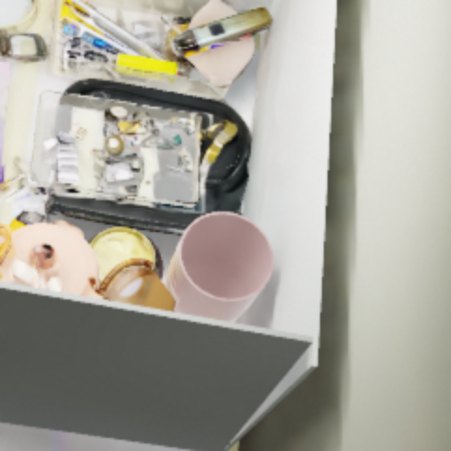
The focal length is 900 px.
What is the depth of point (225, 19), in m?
0.96
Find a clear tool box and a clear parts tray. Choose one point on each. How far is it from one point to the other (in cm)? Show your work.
Clear tool box: pixel (154, 0), depth ≈ 101.1 cm
Clear parts tray: pixel (152, 184), depth ≈ 93.0 cm
Gap in the image plane ≈ 21.7 cm
Depth gap = 101.1 - 93.0 = 8.1 cm
Distance = √(gap in the image plane² + depth gap²) = √(21.7² + 8.1²) = 23.2 cm
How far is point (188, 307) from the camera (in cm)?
73.9
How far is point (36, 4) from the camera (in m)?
0.96
